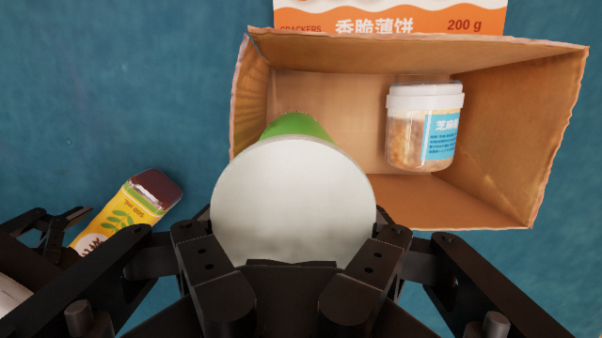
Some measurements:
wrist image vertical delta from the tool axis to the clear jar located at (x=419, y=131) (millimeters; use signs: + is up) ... 32
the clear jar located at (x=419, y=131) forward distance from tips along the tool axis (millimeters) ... 112
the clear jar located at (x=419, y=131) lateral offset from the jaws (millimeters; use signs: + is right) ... 120
